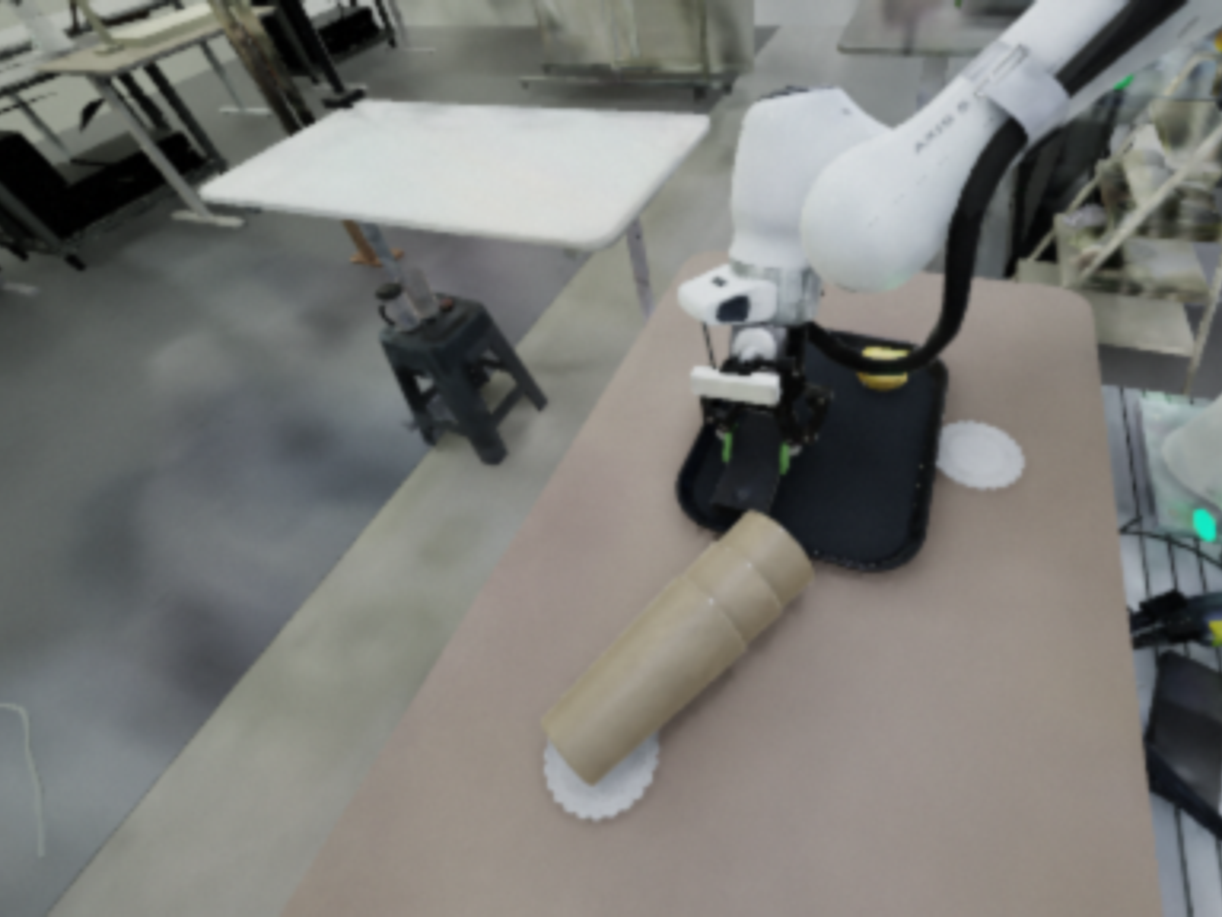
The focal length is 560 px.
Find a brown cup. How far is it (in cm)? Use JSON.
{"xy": [736, 584], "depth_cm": 47.1}
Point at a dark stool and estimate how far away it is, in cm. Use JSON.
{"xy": [456, 380], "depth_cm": 167.0}
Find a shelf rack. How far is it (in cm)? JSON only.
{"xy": [1169, 332], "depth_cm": 167.7}
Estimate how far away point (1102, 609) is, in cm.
51.3
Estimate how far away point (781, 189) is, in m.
0.44
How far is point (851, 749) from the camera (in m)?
0.46
